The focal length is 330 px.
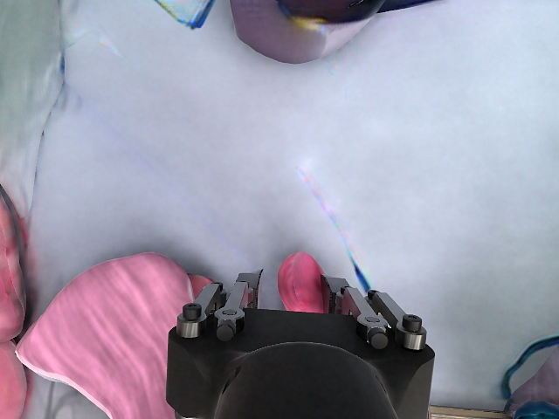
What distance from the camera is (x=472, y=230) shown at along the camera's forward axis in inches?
9.76

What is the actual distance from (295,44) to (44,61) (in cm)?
19.4

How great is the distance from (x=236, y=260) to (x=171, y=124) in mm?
117

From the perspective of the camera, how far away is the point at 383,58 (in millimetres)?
268

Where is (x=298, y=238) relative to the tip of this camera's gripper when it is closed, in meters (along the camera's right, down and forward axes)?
(0.007, -0.025, 0.013)

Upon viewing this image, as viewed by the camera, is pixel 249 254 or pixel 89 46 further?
pixel 89 46

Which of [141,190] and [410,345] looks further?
[141,190]

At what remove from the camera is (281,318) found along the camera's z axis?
0.132 metres

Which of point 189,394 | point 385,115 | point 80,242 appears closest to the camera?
point 189,394

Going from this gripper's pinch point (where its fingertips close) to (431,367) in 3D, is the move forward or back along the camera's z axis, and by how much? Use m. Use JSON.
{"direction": "back", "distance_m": 0.121}

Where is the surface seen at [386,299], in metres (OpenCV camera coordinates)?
(0.046, 0.039, 0.141)

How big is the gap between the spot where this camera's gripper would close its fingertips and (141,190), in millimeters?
127

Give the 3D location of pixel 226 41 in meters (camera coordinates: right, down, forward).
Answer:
(-0.043, -0.137, 0.267)

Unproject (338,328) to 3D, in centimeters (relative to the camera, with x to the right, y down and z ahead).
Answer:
(2.3, 4.6, 12.6)

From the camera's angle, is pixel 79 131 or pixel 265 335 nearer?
pixel 265 335

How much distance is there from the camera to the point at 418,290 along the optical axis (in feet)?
0.788

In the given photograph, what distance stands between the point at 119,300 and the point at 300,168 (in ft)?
0.504

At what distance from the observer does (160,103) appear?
0.845 feet

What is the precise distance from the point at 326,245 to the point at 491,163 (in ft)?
0.478

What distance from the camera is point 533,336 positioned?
0.237 m

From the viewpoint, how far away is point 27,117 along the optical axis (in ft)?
0.811

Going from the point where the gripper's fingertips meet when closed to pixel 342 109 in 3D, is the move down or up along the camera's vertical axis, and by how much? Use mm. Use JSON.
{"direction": "up", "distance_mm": 126}

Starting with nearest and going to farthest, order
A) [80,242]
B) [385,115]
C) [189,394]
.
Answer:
1. [189,394]
2. [80,242]
3. [385,115]

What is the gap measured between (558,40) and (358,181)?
212 mm

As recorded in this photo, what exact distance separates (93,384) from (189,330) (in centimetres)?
14.3

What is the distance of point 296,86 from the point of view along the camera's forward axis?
263 mm

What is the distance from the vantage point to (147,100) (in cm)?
25.8
